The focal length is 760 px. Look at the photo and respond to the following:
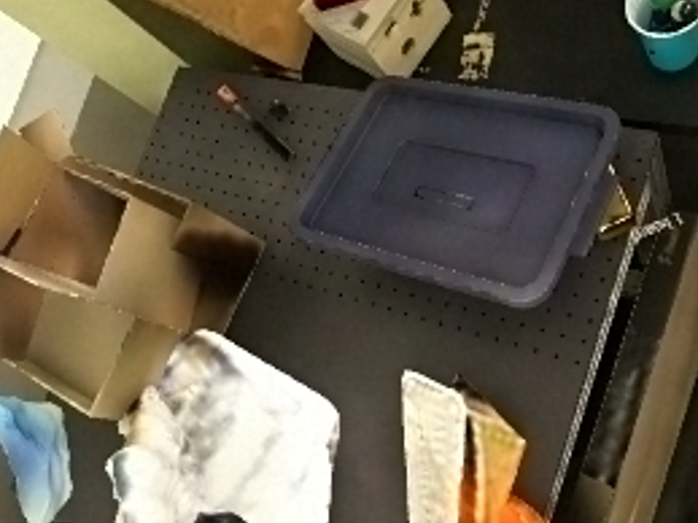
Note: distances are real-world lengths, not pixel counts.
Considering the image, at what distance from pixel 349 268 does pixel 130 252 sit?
0.927 feet

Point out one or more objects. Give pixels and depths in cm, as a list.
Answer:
- bin lid (402, 192): 94.1 cm
- wooden cube (384, 60): 109.3 cm
- big carton (68, 314): 104.7 cm

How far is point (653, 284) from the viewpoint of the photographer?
987mm

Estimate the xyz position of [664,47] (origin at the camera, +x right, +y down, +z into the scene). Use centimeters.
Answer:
(38.2, -25.9, 90.2)

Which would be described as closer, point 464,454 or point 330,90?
point 464,454

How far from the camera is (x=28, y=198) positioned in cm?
90.2

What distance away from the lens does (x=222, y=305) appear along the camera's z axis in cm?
105.0

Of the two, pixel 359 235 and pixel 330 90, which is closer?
pixel 359 235

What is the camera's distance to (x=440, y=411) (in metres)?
0.82

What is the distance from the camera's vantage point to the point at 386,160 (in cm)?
97.2

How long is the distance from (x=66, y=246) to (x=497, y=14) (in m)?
0.68

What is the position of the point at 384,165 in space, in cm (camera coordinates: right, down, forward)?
(4.6, -12.1, 96.9)

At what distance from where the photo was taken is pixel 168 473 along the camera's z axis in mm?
862

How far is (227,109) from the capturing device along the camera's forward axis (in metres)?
1.20

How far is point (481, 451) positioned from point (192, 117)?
2.347 feet

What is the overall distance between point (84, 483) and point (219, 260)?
1.303 ft

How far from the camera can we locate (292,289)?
3.432ft
